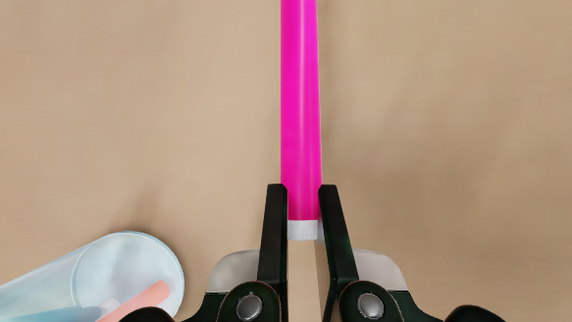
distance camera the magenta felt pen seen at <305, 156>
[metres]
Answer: Approx. 0.083 metres.
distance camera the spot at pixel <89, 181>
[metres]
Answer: Approx. 0.186 metres.
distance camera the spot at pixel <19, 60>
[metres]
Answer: Approx. 0.181 metres.
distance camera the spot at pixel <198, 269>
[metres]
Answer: Approx. 0.190 metres.
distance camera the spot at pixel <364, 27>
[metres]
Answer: Approx. 0.177 metres.
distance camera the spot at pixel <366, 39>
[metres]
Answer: Approx. 0.177 metres.
